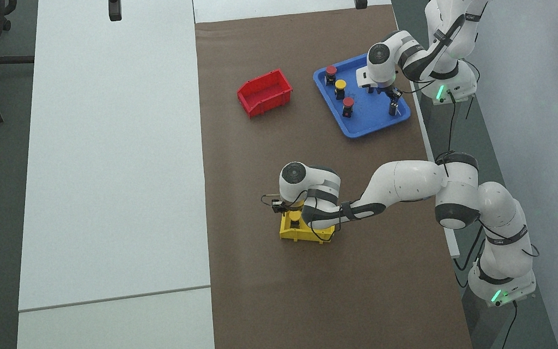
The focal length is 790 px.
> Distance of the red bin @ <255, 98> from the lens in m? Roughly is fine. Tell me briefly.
About 3.0 meters.
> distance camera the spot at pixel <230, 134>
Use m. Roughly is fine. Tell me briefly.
Maybe 2.9 meters.
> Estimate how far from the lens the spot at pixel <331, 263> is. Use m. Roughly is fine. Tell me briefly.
About 2.6 meters from the camera.
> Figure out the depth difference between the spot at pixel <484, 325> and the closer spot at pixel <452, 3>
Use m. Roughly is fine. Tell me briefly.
By about 0.4 meters.
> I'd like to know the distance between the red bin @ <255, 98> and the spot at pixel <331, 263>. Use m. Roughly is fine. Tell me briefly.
Estimated: 0.7 meters.
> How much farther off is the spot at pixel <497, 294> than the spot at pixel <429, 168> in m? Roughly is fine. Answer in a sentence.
The spot at pixel <497, 294> is farther by 0.5 meters.
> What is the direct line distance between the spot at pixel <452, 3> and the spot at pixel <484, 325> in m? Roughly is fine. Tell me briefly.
Close to 1.2 meters.
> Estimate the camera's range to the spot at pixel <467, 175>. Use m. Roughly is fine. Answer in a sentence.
Its depth is about 2.2 meters.
